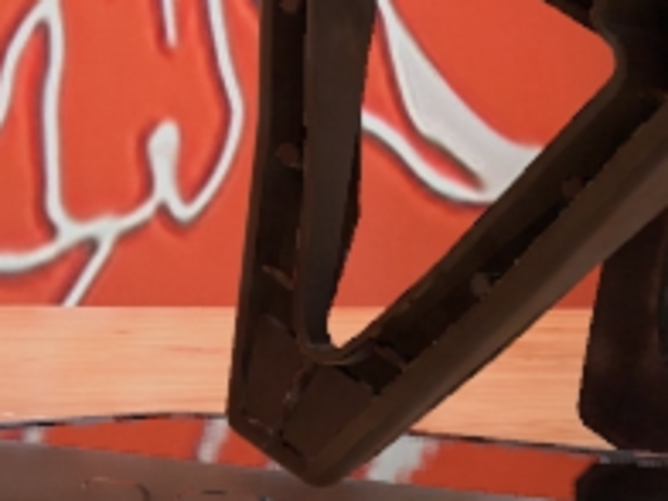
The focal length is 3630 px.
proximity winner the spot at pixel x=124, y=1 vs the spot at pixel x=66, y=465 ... the spot at pixel x=66, y=465
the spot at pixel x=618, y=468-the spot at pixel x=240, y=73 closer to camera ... the spot at pixel x=618, y=468
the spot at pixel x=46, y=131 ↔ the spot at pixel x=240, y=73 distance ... 8.5cm
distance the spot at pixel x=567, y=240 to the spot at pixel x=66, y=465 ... 8.5cm
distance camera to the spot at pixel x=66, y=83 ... 107.0cm
